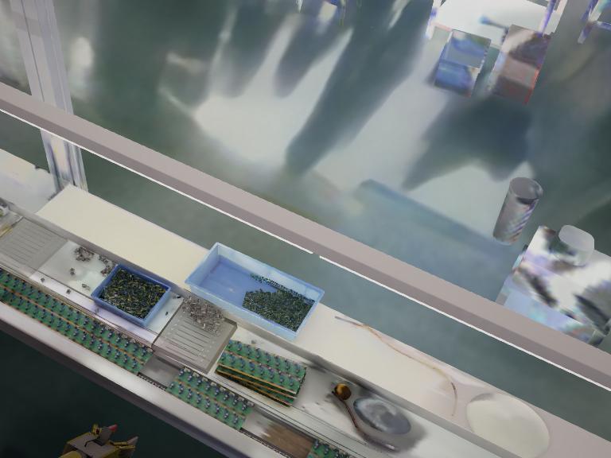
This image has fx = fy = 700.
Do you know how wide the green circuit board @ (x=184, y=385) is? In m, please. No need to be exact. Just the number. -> 0.1
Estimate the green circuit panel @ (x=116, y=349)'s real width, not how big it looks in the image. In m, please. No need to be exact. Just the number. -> 0.1
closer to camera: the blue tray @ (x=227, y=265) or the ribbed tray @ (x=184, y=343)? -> ribbed tray
